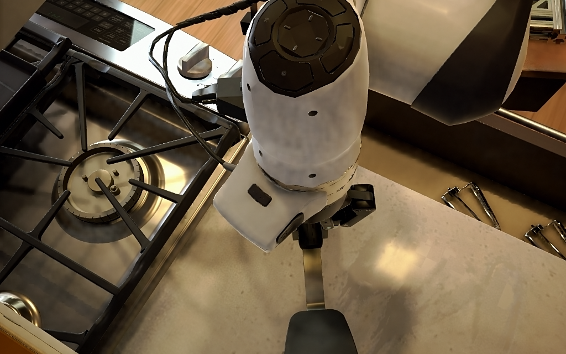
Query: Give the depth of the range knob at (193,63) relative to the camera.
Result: around 80.8 centimeters
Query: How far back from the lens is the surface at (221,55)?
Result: around 86.6 centimeters
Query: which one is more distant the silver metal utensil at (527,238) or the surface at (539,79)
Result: the surface at (539,79)
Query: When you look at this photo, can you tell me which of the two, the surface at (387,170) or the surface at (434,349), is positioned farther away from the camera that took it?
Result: the surface at (387,170)
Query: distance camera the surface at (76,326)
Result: around 71.8 centimeters
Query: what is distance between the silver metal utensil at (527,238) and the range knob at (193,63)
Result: around 57.2 centimeters
